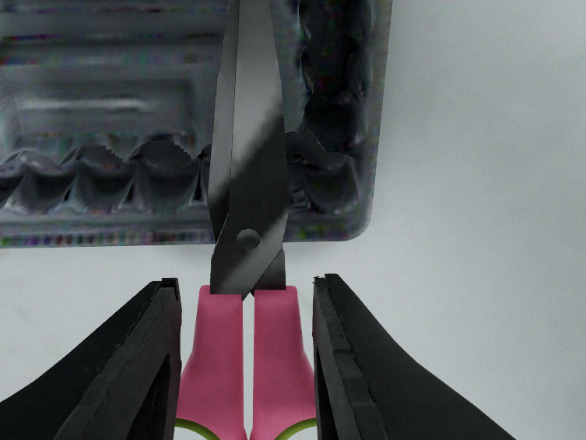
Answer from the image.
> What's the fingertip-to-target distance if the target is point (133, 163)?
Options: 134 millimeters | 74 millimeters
74 millimeters
